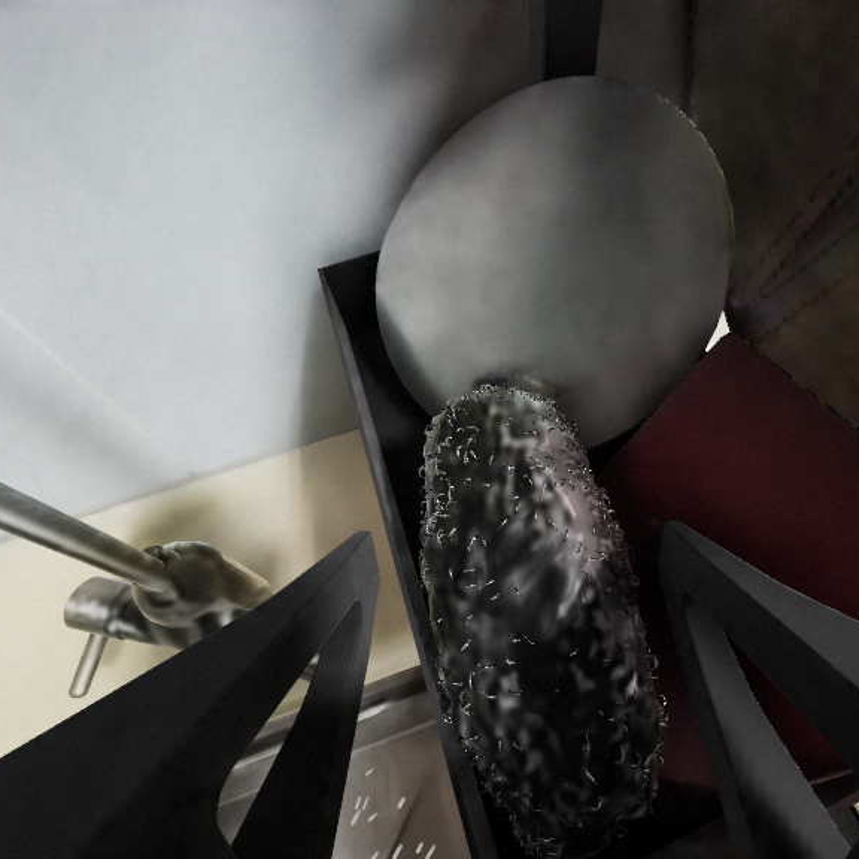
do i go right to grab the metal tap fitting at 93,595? No
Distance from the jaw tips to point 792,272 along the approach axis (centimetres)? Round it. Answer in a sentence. The gripper's remaining advance to be level with point 792,272 is 11 cm.
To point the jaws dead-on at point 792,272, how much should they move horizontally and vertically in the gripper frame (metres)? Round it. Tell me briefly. The gripper should go 0.11 m right and 0.04 m up.
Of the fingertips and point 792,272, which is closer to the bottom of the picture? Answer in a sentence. The fingertips are nearer the bottom of the picture than point 792,272.
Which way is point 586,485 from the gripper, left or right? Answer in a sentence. Horizontally, point 586,485 is offset from the gripper to the right.
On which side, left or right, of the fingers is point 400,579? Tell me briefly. Point 400,579 lies to the gripper's left.
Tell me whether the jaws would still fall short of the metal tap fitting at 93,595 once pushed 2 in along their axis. No
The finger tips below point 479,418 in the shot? Yes.
